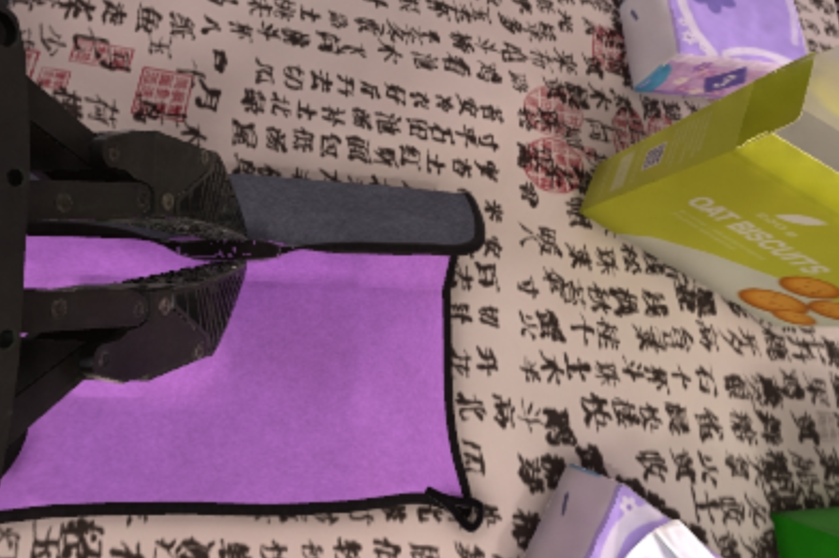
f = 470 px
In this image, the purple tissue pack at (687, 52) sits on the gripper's right.
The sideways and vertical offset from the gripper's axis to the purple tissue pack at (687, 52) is 283 millimetres to the right and 155 millimetres up.
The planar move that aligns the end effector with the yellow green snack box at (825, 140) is 312 millimetres to the right and 64 millimetres up.
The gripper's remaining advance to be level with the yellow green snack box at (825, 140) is 104 millimetres.
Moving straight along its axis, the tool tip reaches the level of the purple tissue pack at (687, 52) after 192 millimetres.
